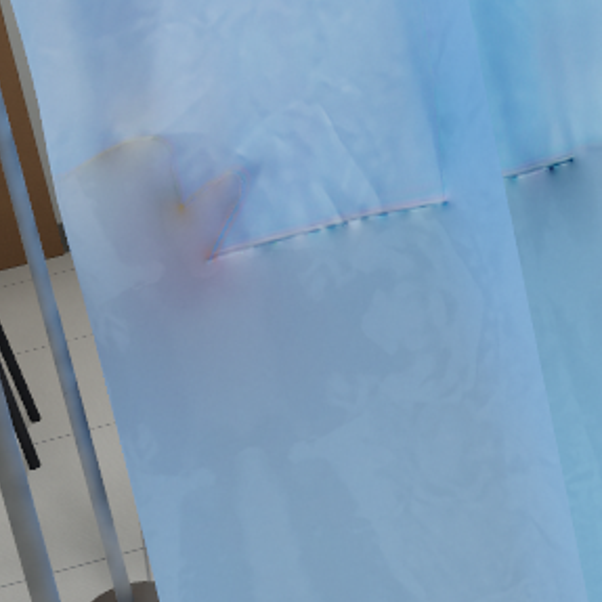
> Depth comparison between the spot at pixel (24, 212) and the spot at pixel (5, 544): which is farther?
The spot at pixel (5, 544)
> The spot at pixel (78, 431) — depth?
2.59 m
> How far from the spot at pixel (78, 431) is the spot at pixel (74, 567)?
0.36 m
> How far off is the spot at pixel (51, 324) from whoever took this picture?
2.54 m
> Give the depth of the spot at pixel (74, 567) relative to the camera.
2.86 m
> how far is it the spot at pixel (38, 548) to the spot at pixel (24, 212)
1.00 m
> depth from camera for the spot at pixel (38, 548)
1.56 m
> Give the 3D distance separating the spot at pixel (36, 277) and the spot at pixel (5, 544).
0.67 m
